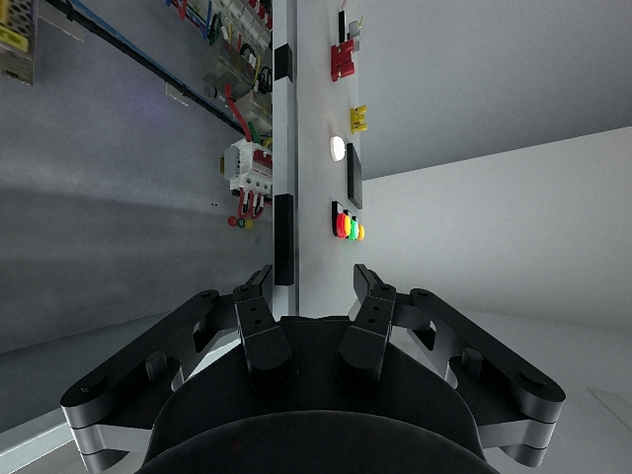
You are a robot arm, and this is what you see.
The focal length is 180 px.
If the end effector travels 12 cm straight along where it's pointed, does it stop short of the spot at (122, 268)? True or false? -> False
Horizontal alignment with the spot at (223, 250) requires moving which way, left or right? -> Left
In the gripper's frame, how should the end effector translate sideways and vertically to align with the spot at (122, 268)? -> 22.8 cm left; 2.1 cm down
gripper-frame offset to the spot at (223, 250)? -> 16.0 cm left; 3.1 cm down; 17.4 cm forward
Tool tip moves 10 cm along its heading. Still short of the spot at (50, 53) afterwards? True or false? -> False
